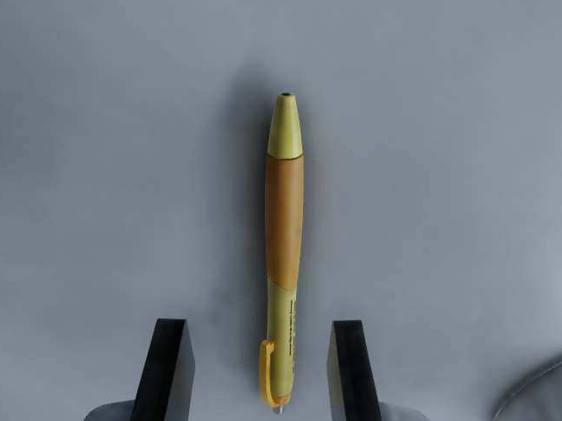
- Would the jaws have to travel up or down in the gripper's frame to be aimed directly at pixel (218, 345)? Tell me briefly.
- The gripper should go down.
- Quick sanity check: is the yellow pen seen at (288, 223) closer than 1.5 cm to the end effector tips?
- no
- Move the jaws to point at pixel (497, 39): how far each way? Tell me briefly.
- 6.4 cm to the right and 7.5 cm up.
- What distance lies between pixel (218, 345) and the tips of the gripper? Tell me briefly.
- 5.5 cm from the fingertips.
